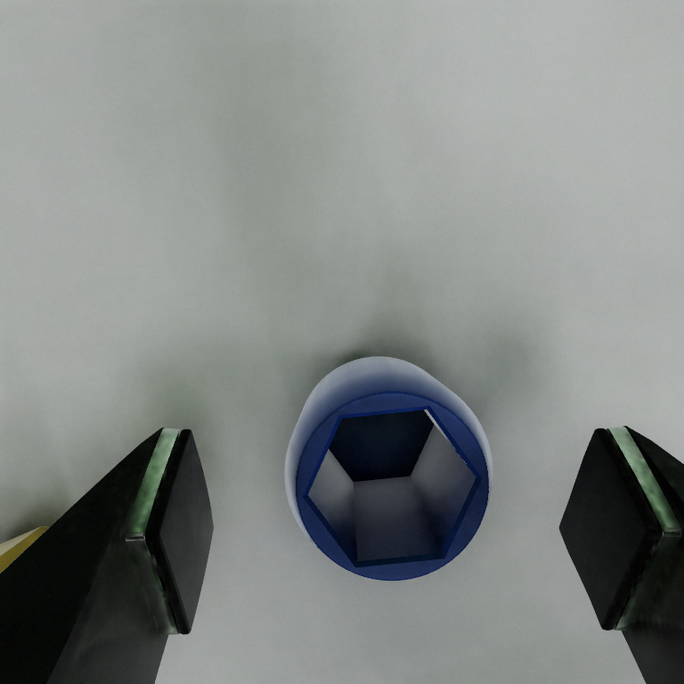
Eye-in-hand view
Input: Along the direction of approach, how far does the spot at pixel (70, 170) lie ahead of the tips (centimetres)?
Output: 7.1
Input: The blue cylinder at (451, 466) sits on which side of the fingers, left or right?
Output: right
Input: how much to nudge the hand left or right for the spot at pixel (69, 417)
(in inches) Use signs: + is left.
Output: 3.3
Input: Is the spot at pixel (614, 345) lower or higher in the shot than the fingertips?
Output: Higher.
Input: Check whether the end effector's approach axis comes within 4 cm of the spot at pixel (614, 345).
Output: Nope.
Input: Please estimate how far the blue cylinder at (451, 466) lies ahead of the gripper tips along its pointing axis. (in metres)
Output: 0.008
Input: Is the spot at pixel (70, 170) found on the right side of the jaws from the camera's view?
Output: Nope.
